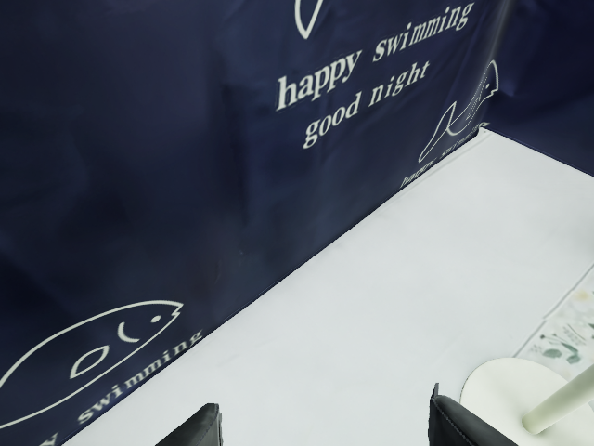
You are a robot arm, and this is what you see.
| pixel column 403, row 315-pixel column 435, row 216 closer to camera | pixel column 403, row 315 |
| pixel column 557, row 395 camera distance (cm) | 33.1 |
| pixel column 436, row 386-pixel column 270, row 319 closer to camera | pixel column 436, row 386 |
